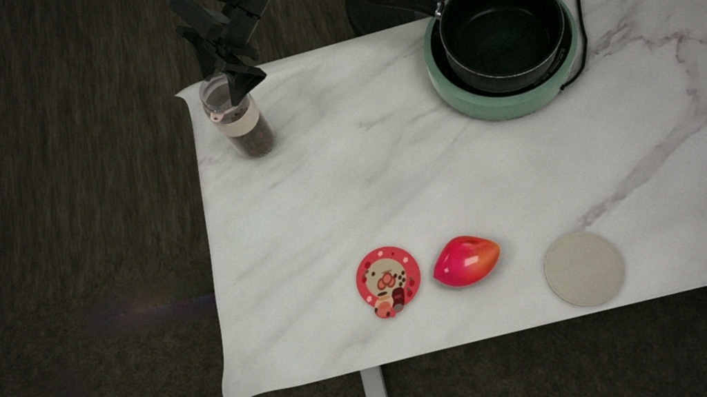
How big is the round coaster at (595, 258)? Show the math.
True size ≈ 12.4 cm
Edge pixels: (544, 269), (624, 269)
Size in pixels = 624 - 544 = 80 px
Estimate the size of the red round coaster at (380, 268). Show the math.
True size ≈ 11.0 cm
Edge pixels: (363, 299), (413, 258)
Size in pixels = sqrt((413 - 363)^2 + (299 - 258)^2) = 65 px
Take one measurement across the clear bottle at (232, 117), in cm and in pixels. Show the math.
True size ≈ 8.3 cm
Edge pixels: (218, 130), (254, 99)
Size in pixels = sqrt((254 - 218)^2 + (130 - 99)^2) = 48 px
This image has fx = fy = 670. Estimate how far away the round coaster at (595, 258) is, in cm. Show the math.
Depth = focal length * true size / size in pixels = 670 * 12.4 / 80 = 103.8 cm
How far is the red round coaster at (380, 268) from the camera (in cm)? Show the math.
Depth = focal length * true size / size in pixels = 670 * 11.0 / 65 = 113.4 cm
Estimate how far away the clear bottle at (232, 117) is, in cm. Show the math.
Depth = focal length * true size / size in pixels = 670 * 8.3 / 48 = 115.9 cm
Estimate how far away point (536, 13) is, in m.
1.183
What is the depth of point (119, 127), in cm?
227.8
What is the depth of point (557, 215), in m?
1.130
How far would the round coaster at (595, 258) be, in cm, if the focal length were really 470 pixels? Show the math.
Depth = focal length * true size / size in pixels = 470 * 12.4 / 80 = 72.8 cm
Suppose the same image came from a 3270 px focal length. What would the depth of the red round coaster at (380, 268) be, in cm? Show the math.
Depth = focal length * true size / size in pixels = 3270 * 11.0 / 65 = 553.4 cm
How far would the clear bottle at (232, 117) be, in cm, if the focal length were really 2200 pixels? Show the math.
Depth = focal length * true size / size in pixels = 2200 * 8.3 / 48 = 380.4 cm
